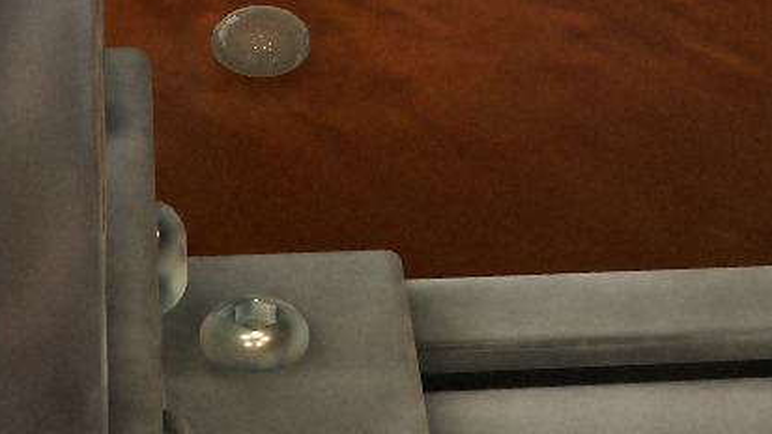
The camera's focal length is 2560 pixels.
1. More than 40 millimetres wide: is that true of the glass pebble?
no
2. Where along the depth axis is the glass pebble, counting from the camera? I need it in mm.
roughly 463 millimetres
